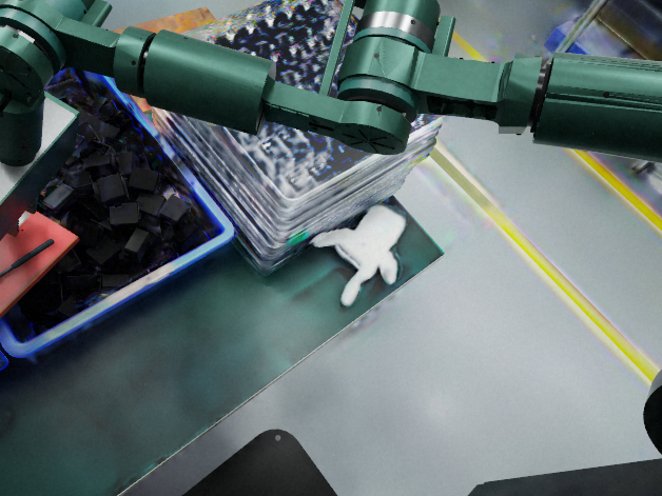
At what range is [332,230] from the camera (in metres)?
0.888

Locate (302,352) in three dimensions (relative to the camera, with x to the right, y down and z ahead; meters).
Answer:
(-0.047, 0.170, 0.806)

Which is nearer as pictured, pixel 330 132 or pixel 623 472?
pixel 623 472

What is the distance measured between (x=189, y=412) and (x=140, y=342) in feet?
0.429

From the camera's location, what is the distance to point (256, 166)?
69.5cm

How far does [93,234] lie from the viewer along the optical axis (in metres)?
0.724

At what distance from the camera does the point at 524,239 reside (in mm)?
2063

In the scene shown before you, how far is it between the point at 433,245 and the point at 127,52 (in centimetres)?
71.5

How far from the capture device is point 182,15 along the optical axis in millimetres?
1101

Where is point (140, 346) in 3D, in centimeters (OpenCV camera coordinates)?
(-29.0, 15.1, 75.2)

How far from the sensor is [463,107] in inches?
15.60

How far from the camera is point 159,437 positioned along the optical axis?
2.295ft

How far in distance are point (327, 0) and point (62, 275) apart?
2.121 feet

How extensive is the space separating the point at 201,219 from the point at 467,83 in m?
0.552

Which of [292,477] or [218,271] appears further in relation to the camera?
[292,477]

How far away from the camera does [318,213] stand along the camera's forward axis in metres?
0.730

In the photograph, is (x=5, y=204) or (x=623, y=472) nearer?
(x=623, y=472)
